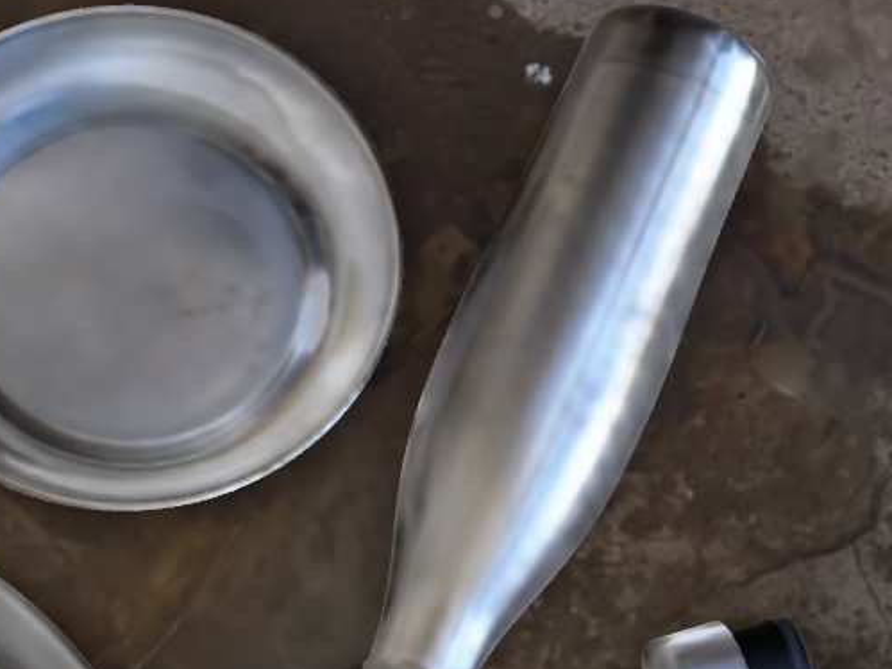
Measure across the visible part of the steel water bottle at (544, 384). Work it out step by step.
Physical size: about 6.7 cm
Opposite edges: (443, 339), (643, 428)
Size in the image = sqrt((643 - 443)^2 + (428 - 339)^2) = 219 px
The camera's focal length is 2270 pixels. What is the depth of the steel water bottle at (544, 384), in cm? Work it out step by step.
Depth = focal length * physical size / size in the image = 2270 * 6.7 / 219 = 69.4 cm
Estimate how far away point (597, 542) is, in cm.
73.6
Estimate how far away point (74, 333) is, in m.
0.748
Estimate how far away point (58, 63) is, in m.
0.768
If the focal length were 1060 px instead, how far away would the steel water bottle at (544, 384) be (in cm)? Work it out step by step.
Depth = focal length * physical size / size in the image = 1060 * 6.7 / 219 = 32.4 cm
